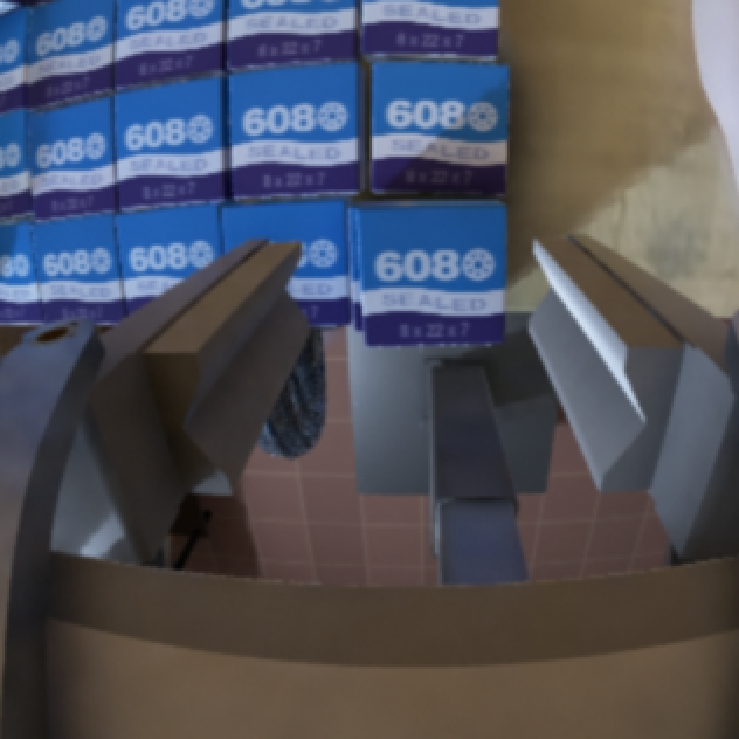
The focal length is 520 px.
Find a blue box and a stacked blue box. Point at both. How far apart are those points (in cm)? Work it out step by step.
Blue box: pixel (431, 293), depth ~ 12.7 cm
Stacked blue box: pixel (454, 139), depth ~ 12.6 cm
Difference in the image plane ~ 4.1 cm
Depth difference = 12.7 - 12.6 = 0.1 cm
Total distance = sqrt(difference in the image plane**2 + depth difference**2) = sqrt(4.1**2 + 0.1**2) = 4.1 cm
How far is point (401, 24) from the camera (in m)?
0.115
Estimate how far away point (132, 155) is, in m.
0.124
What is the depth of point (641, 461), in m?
0.063
